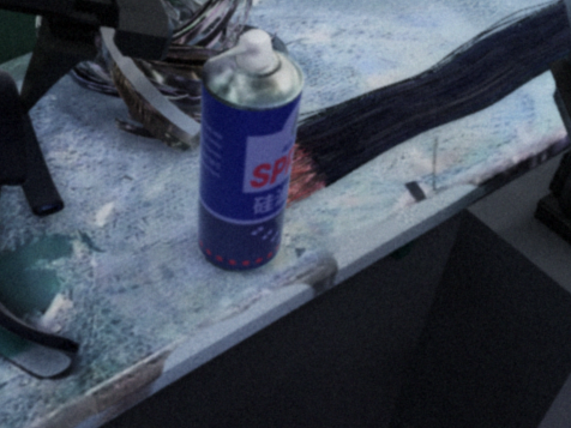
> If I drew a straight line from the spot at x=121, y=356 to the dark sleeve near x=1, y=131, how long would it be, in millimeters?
The real-world distance between the spot at x=121, y=356 and the dark sleeve near x=1, y=131 is approximately 175 mm.
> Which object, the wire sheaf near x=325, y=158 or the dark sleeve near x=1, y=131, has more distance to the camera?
When the wire sheaf near x=325, y=158 and the dark sleeve near x=1, y=131 are compared by camera distance, the farther is the wire sheaf.
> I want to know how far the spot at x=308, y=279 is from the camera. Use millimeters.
Looking through the camera, the spot at x=308, y=279 is about 675 mm away.
